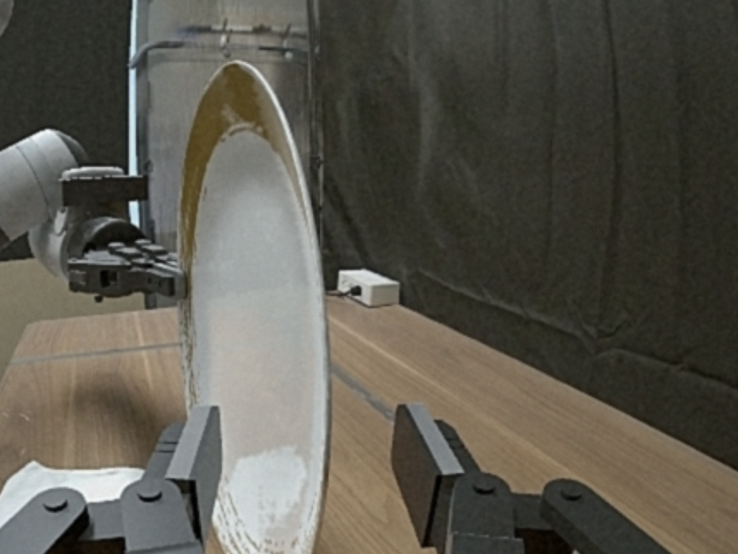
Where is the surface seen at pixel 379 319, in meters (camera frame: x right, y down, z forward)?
(0.019, 0.077, 0.891)

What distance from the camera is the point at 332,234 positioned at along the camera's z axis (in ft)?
3.814

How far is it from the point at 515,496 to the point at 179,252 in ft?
0.962

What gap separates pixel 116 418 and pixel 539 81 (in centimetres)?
70.8

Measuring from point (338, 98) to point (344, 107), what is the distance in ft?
0.131

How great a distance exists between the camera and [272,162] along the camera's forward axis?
18.4cm

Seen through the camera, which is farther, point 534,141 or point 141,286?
point 534,141

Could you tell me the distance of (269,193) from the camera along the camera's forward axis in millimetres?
195

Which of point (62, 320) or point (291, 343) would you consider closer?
point (291, 343)

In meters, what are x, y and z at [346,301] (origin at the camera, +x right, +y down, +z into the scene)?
(-0.046, 0.051, 0.996)

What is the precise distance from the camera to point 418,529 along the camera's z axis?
104 mm

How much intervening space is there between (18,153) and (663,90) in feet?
2.344

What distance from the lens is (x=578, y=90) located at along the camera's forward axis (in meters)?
0.569

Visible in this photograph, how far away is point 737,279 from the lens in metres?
0.419

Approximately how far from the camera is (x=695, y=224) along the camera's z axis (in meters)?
0.456

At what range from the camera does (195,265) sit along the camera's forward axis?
0.316m

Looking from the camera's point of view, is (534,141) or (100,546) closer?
(100,546)
